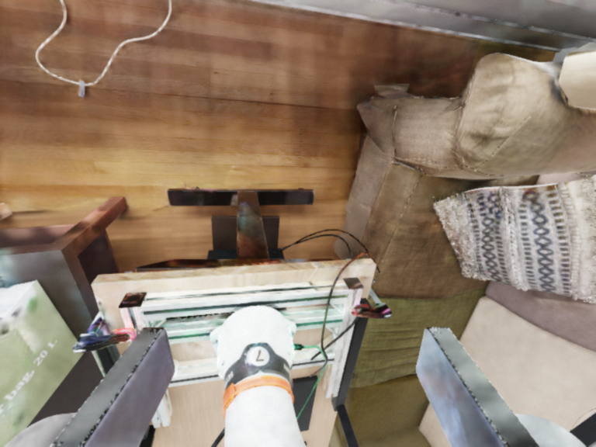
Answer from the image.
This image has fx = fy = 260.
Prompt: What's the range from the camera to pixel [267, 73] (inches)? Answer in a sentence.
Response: Pixel [267, 73] sits about 40.4 inches away.

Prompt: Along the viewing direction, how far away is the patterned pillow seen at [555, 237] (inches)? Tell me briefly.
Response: Looks like 30.0 inches.

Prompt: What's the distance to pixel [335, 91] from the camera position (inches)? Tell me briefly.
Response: Around 43.7 inches.

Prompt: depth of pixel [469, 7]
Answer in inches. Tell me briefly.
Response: About 34.5 inches from the camera.

